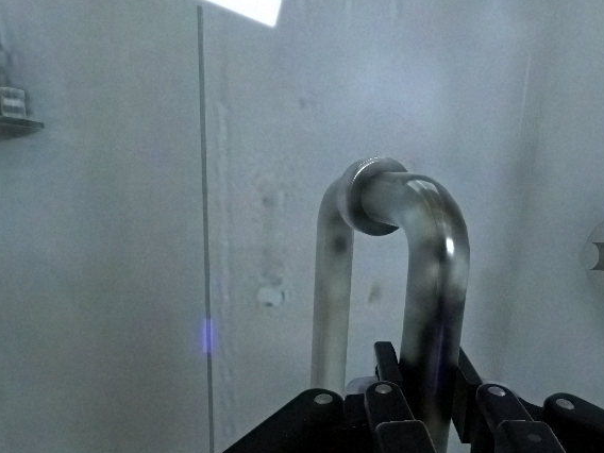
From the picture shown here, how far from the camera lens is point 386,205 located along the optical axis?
0.146 metres

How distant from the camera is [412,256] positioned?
0.421ft

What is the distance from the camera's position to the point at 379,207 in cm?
15.1

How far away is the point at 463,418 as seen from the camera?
121 mm

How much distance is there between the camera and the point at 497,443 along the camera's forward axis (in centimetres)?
8.9

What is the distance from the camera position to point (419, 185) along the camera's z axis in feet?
0.438

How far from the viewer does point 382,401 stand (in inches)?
4.18

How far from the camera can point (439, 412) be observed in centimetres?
12.6

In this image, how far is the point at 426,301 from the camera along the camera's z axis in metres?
0.123
